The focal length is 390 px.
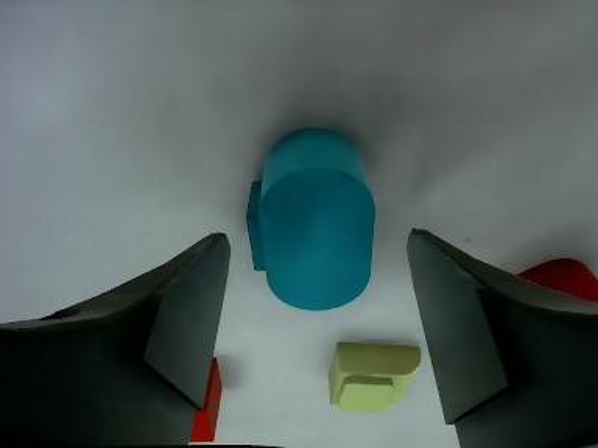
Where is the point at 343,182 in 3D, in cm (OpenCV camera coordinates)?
(1.4, -1.3, 12.1)

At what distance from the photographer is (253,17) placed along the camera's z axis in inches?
4.82

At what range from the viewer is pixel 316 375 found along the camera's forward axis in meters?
0.236

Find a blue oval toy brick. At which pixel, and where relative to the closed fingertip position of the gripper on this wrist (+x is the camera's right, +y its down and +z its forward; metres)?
(313, 171), offset (-0.002, -0.017, -0.027)

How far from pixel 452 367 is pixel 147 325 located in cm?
8.2

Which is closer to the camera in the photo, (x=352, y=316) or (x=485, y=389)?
(x=485, y=389)

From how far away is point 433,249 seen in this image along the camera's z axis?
0.119 metres

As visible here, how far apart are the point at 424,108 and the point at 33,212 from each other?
0.160m

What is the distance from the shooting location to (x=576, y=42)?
0.413ft

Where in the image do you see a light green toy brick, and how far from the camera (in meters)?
(383,377), 0.204 meters

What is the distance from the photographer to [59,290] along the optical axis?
0.191 meters

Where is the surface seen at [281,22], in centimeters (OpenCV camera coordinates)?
(-0.5, -6.3, 12.3)

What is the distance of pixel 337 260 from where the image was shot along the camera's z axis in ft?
0.457

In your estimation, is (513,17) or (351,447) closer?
(513,17)

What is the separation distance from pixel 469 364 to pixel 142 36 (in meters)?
0.135

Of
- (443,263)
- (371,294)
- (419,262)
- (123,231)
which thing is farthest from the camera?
(371,294)

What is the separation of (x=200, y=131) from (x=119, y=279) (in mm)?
88

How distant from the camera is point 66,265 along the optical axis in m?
0.182

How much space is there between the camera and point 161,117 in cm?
14.1
